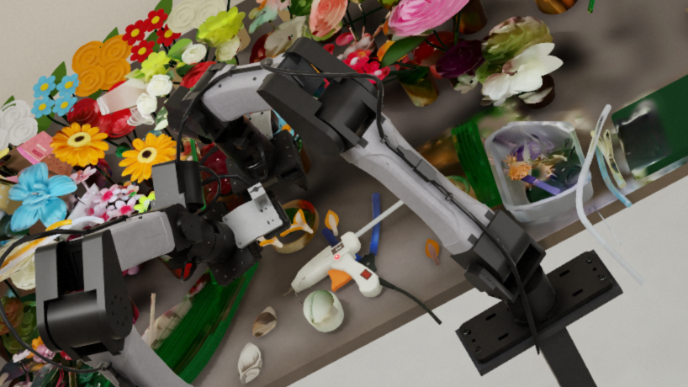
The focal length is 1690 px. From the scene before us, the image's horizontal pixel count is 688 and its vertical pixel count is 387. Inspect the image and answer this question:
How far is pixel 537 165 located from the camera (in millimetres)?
2363

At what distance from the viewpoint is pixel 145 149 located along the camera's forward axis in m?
2.508

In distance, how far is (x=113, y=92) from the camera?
2525mm

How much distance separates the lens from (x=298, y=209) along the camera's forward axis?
248.6cm

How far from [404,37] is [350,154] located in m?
0.431

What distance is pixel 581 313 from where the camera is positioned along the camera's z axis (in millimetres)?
2146

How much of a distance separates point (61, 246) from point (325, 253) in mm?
516

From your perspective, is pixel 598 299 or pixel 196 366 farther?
pixel 196 366

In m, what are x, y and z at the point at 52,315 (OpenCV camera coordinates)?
(-0.331, 0.139, 1.917)

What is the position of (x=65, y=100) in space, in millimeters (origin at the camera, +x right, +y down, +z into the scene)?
(-436, -145, 2639)

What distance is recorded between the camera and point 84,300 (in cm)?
190.8

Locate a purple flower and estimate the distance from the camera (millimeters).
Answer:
(464, 63), 2425 millimeters

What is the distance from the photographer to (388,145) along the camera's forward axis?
2.044m

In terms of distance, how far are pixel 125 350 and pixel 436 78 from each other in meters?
0.821

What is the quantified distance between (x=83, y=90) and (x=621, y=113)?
86.8cm

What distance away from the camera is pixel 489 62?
241.1 cm
